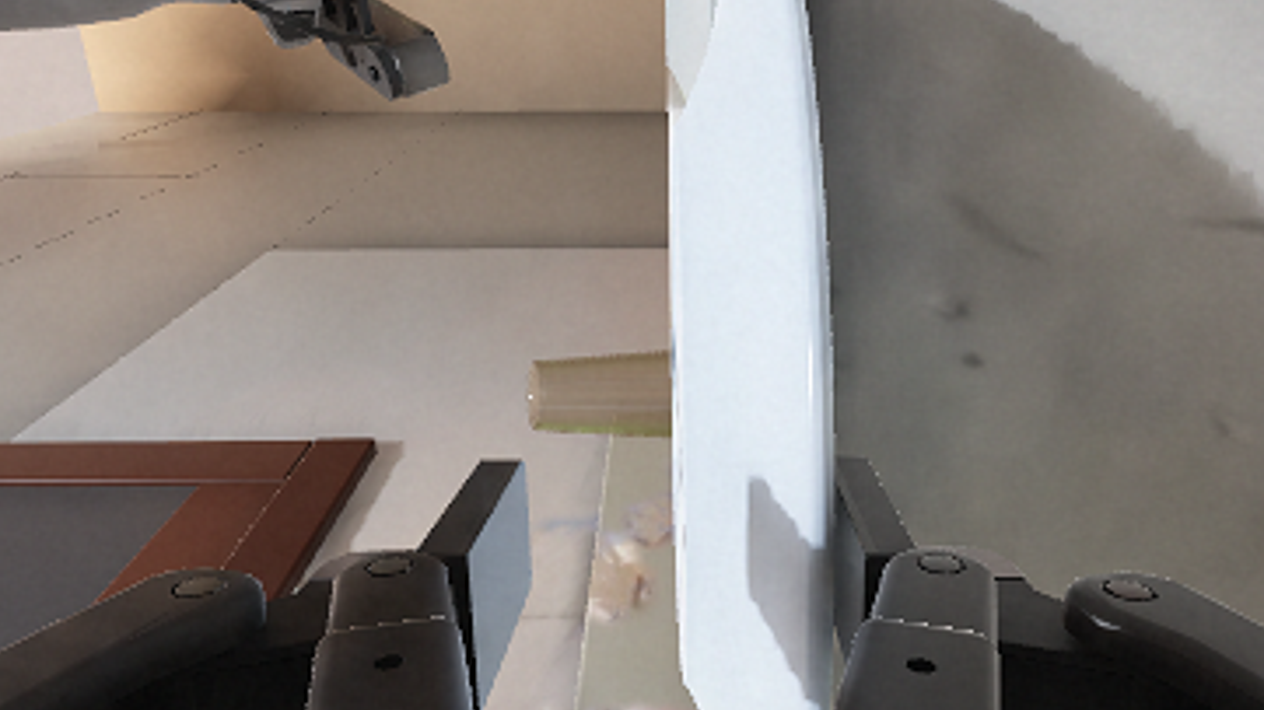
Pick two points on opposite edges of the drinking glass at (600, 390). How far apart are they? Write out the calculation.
Physical size ≈ 5.3 cm
Endpoints: (600, 357), (600, 433)
Size in the image = 433 - 357 = 76 px
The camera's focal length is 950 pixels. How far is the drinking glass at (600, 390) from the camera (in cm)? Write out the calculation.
Depth = focal length * physical size / size in the image = 950 * 5.3 / 76 = 66.2 cm
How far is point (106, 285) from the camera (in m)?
1.13
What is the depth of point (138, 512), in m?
0.66
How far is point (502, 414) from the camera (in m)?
0.81
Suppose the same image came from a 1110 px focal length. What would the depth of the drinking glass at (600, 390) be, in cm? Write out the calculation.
Depth = focal length * physical size / size in the image = 1110 * 5.3 / 76 = 77.4 cm
